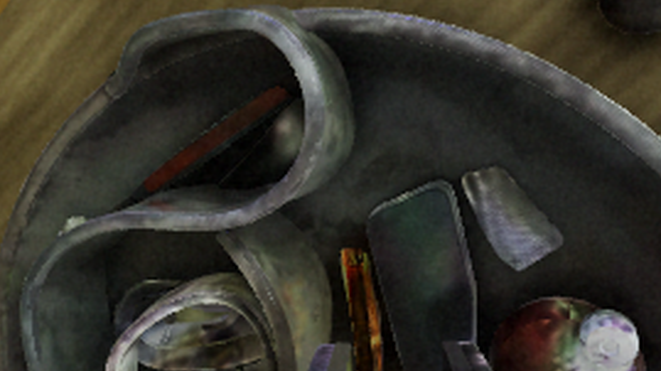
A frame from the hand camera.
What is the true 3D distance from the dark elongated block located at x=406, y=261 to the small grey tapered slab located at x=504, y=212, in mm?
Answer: About 36mm
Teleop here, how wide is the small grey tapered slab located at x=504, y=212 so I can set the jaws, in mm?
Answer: About 19mm
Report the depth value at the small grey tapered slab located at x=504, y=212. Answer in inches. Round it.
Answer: About 7in
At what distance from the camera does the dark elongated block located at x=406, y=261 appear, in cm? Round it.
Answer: About 17cm
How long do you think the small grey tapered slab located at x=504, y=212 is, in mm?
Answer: About 37mm
